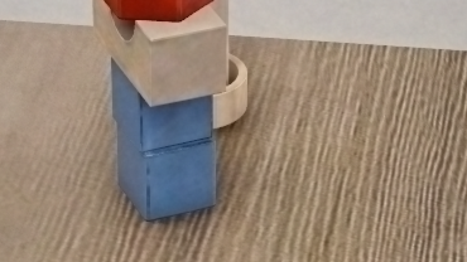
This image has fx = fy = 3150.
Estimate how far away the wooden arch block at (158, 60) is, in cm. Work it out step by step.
Physical size: about 3.0 cm
Edge pixels: (157, 105), (159, 21)
Apparent size = sqrt((159 - 157)^2 + (105 - 21)^2) = 84 px
Distance = focal length * physical size / apparent size = 3150 * 3.0 / 84 = 112.5 cm
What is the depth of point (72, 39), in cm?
128.9
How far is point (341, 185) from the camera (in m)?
1.193
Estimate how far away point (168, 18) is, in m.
1.120
